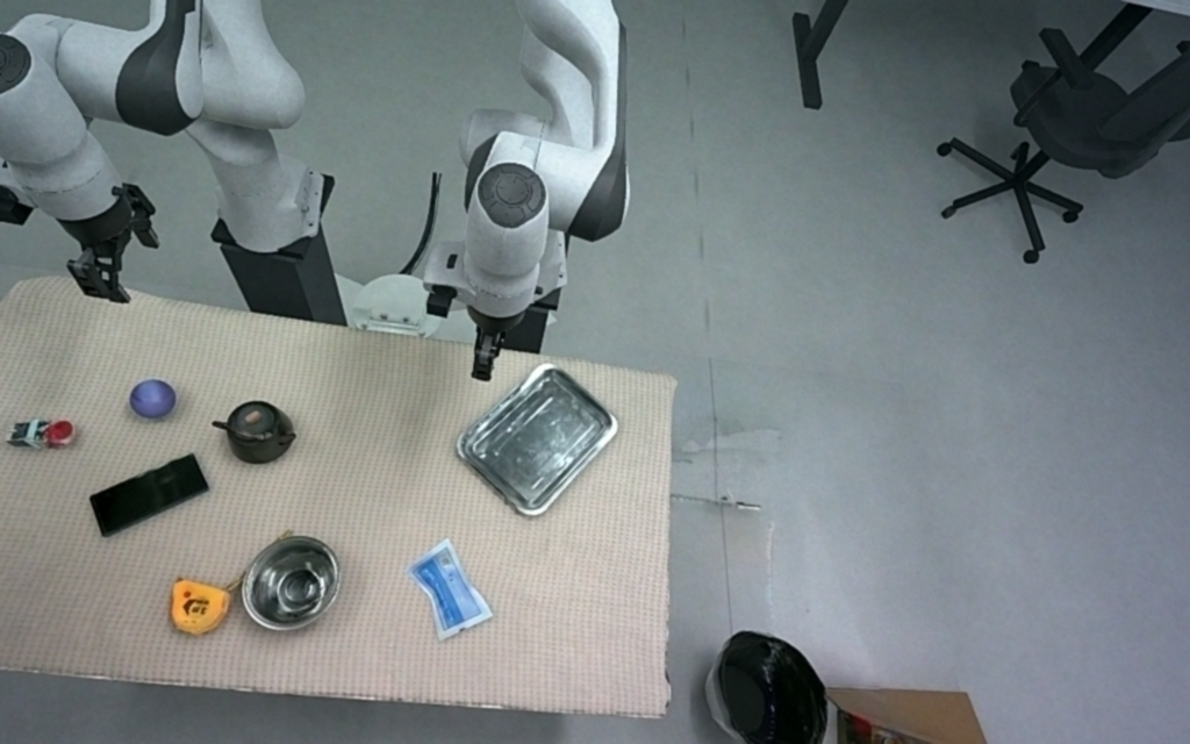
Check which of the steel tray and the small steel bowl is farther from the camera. the steel tray
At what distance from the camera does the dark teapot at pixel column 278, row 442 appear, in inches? ~44.2 inches
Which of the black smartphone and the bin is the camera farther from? the bin
